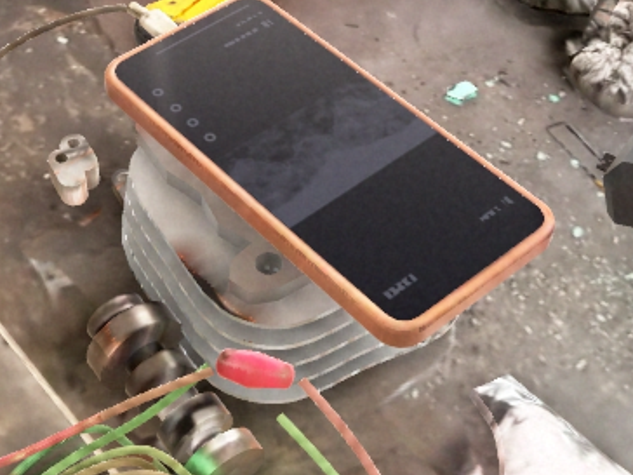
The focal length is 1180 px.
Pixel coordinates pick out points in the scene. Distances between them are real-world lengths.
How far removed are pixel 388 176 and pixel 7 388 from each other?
0.528 feet

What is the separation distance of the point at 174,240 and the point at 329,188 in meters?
0.08

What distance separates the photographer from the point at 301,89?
45.5 cm

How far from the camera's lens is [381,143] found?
43.9cm

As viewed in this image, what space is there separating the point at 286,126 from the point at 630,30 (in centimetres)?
26.8

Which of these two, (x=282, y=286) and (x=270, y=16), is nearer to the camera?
(x=282, y=286)

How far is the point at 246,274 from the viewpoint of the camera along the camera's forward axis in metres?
0.45

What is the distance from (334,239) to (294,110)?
65 mm

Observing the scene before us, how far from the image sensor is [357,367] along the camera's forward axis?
48.1cm

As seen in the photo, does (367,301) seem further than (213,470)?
No

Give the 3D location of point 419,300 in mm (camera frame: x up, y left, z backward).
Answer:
(-21, -34, -393)

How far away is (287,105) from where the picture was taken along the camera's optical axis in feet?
1.47

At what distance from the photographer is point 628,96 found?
1.979 ft

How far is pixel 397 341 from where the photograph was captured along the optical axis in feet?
1.27

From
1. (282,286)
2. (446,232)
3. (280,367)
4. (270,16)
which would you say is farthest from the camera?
(270,16)

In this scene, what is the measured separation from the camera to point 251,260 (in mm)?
450

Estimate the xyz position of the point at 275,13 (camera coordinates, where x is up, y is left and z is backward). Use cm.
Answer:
(9.2, 1.7, -48.4)
